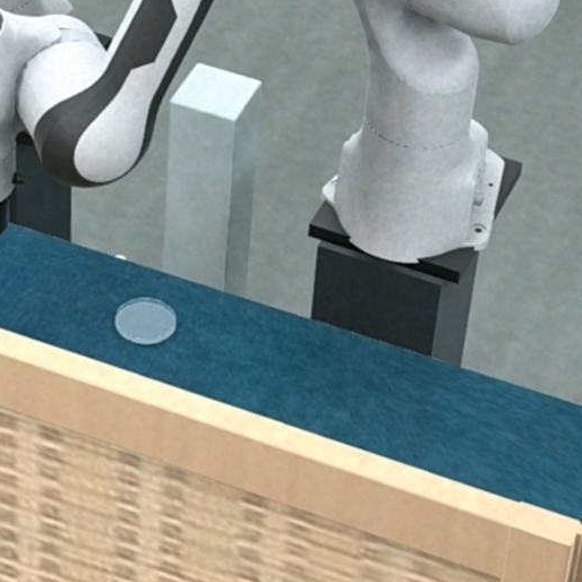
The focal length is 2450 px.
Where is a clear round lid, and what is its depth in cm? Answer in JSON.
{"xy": [154, 316], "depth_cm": 250.2}
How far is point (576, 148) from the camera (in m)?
3.934
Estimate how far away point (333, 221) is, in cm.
260.4
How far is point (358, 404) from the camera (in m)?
2.423
